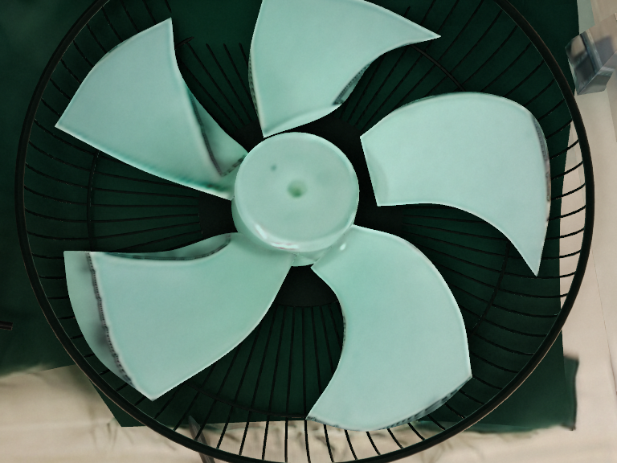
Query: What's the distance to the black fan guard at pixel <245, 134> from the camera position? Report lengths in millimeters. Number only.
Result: 761
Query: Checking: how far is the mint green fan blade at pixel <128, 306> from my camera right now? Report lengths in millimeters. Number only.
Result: 703
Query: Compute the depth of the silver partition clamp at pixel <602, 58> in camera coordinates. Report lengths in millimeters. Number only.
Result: 757
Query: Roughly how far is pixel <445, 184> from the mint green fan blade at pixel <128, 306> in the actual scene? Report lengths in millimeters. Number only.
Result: 179
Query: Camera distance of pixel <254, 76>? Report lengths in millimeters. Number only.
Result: 731
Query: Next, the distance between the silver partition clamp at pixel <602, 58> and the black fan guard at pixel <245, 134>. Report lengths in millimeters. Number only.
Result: 197
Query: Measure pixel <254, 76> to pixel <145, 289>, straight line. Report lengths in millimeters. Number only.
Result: 124
